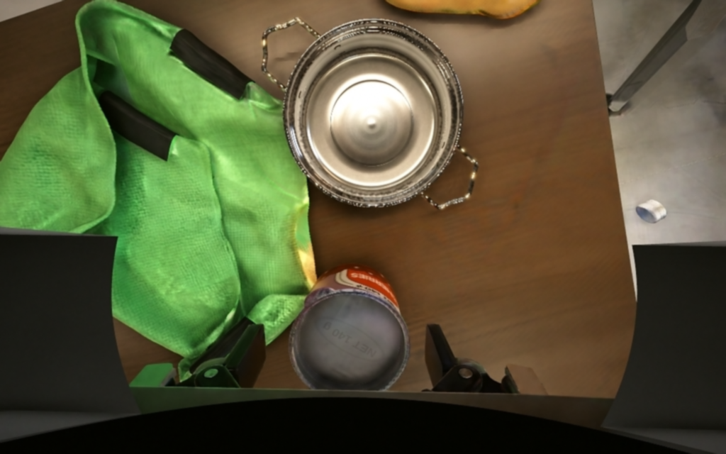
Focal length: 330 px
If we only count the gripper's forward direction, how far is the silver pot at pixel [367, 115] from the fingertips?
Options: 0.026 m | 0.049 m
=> 0.049 m
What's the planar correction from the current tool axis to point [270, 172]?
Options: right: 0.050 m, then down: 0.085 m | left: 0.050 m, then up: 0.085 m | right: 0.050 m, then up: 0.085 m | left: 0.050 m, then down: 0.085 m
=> left: 0.050 m, then up: 0.085 m
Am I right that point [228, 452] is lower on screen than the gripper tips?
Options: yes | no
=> yes
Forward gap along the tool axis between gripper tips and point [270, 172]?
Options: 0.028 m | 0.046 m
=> 0.046 m
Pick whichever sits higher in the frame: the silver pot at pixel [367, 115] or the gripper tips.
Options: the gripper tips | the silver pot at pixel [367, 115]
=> the silver pot at pixel [367, 115]
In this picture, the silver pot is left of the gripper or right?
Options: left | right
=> right
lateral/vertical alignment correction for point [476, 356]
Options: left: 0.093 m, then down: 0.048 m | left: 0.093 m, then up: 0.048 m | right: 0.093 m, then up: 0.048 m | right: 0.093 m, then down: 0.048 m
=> right: 0.093 m, then down: 0.048 m
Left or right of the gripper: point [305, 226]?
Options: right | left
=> left
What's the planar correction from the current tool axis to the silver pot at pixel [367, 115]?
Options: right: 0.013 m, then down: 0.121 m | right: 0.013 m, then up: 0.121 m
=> right: 0.013 m, then up: 0.121 m
